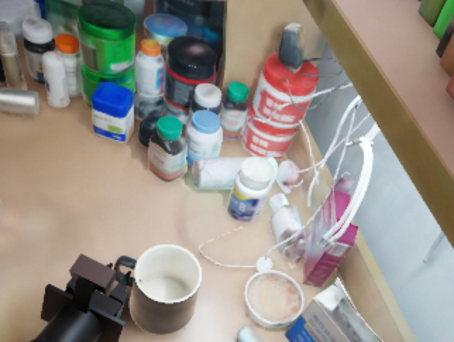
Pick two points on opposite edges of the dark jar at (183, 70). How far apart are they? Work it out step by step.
Real size ≈ 9.4 cm
Opposite edges: (165, 69), (215, 73)
Size in pixels = √((215 - 165)² + (73 - 69)²) = 50 px
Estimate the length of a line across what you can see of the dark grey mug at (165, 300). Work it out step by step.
Real size ≈ 12.4 cm
Opposite edges: (150, 248), (175, 331)
Size in pixels = √((175 - 150)² + (331 - 248)²) = 87 px
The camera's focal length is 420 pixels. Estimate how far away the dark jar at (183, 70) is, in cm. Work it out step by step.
Distance = focal length · real size / size in pixels = 420 · 9.4 / 50 = 79.0 cm
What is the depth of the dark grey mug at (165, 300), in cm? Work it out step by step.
Distance = focal length · real size / size in pixels = 420 · 12.4 / 87 = 59.9 cm
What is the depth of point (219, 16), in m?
0.86
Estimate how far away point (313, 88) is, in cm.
73.4
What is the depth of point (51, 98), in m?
0.80
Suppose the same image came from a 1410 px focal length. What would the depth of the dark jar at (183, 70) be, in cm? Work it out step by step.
Distance = focal length · real size / size in pixels = 1410 · 9.4 / 50 = 265.1 cm
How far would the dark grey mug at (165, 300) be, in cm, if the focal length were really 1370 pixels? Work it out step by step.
Distance = focal length · real size / size in pixels = 1370 · 12.4 / 87 = 195.3 cm
